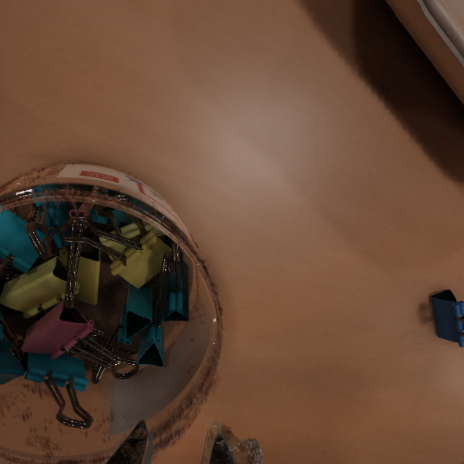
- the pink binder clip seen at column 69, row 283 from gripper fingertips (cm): 8.2
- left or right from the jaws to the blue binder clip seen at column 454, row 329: right
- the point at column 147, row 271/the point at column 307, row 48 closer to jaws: point at column 147, row 271
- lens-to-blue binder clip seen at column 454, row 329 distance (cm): 23.7
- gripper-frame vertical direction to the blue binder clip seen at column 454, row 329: down
